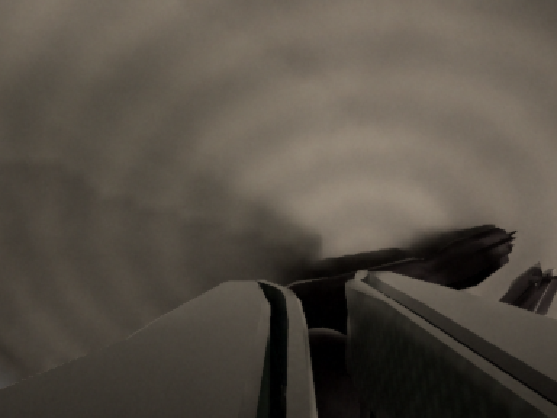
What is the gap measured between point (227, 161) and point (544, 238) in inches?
1.47

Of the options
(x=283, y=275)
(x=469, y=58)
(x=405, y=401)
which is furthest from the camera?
(x=283, y=275)

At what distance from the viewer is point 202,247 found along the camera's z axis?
8.9 centimetres

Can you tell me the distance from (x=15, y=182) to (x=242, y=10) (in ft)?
0.108

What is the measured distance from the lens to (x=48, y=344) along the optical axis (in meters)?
0.102

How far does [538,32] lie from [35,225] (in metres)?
0.057

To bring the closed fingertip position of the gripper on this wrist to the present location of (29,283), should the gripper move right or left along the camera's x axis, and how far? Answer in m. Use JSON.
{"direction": "left", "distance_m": 0.035}

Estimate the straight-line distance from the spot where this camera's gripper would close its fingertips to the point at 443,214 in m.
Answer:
0.021

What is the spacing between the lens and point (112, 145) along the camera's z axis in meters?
0.078

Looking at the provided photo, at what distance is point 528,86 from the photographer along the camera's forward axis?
7.3cm

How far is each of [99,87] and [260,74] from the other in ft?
0.052

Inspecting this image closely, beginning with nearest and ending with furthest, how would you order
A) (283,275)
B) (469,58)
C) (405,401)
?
(405,401)
(469,58)
(283,275)

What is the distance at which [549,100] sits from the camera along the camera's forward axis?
0.074 metres

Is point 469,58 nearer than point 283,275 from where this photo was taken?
Yes

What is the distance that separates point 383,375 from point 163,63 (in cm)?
3.7

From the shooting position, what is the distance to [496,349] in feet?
0.128

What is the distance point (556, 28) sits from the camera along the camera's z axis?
69 millimetres

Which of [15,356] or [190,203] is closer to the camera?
[190,203]

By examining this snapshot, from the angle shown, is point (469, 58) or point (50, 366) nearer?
point (469, 58)

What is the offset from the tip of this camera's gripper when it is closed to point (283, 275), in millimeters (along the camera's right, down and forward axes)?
(-3, -7, 13)

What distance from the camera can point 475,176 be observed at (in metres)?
0.081

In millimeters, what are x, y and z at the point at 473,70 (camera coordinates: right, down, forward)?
(18, -13, 72)

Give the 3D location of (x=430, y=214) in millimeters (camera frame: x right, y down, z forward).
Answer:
(17, 1, 84)

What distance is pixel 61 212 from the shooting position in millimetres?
85

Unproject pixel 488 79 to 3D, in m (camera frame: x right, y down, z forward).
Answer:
(0.020, -0.012, 0.072)

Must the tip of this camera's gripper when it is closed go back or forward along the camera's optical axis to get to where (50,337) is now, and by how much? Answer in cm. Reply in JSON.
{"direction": "forward", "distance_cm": 2.2}
